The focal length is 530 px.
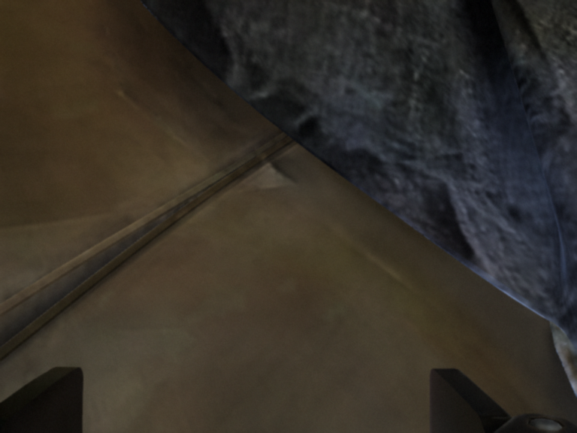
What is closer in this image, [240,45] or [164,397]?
[164,397]

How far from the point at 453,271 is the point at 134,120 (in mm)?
247

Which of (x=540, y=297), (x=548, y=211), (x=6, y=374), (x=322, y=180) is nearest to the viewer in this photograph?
(x=6, y=374)

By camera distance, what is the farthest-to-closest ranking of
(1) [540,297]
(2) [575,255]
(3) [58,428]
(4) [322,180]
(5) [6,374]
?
1. (4) [322,180]
2. (1) [540,297]
3. (2) [575,255]
4. (5) [6,374]
5. (3) [58,428]

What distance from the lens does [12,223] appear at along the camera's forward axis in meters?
0.287

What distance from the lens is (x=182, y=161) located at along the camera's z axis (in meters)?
0.360

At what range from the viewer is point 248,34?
313 mm

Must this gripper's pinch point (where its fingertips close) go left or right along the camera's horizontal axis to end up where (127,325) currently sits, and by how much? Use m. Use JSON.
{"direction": "left", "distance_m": 0.075}

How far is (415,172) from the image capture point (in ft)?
1.073

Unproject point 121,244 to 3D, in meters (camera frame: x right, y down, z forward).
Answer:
(-0.101, 0.017, 0.324)

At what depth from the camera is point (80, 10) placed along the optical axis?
1.227 ft

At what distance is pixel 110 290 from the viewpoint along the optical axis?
28.9 cm

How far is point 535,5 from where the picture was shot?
0.293 metres

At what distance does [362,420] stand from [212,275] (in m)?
0.113

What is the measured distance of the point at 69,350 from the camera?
0.859 ft

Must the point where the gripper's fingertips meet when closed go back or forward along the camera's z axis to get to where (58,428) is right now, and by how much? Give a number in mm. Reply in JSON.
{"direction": "back", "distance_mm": 27}

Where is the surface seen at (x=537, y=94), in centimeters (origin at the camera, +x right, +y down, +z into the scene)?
(13.2, -6.5, 28.4)

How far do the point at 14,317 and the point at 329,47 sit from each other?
22.9cm

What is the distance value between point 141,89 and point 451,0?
0.689 feet

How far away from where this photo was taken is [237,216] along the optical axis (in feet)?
1.127

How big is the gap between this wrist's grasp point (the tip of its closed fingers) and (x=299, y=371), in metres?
0.140

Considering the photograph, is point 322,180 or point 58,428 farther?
point 322,180

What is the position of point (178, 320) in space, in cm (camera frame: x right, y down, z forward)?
(-5.8, 5.5, 28.4)

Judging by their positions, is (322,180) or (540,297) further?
(322,180)

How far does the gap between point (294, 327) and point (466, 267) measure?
164 mm

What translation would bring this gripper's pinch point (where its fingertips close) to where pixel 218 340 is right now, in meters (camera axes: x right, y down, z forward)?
(-0.029, 0.018, 0.135)

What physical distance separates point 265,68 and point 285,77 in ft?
0.043
